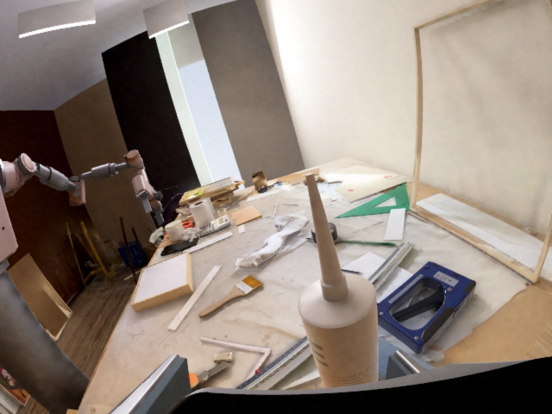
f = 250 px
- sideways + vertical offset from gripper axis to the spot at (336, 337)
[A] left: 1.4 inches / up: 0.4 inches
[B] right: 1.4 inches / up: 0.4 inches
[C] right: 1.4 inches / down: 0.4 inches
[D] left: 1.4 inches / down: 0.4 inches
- C
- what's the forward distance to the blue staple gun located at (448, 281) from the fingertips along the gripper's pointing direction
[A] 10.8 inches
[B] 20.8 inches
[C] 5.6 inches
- A
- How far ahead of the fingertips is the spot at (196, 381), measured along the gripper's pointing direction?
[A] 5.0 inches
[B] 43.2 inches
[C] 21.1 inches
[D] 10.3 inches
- D
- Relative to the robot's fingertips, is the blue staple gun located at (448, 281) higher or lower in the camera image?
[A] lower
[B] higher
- B
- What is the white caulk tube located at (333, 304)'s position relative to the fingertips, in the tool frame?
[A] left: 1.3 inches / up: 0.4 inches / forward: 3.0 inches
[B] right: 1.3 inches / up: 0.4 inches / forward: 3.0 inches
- B
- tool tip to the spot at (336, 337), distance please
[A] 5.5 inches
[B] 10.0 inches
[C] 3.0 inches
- C
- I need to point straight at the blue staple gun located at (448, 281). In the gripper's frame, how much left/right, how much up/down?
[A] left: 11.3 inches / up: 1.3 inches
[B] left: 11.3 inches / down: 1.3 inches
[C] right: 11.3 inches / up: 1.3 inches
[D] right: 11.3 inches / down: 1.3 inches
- D
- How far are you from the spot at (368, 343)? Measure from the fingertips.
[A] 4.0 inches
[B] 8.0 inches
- A
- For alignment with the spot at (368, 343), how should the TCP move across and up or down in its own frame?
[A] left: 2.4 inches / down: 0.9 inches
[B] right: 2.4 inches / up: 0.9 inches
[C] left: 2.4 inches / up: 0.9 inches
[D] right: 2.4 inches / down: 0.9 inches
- D
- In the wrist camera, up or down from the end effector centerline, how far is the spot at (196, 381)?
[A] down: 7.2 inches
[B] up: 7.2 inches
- A
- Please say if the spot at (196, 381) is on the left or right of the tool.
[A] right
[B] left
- B
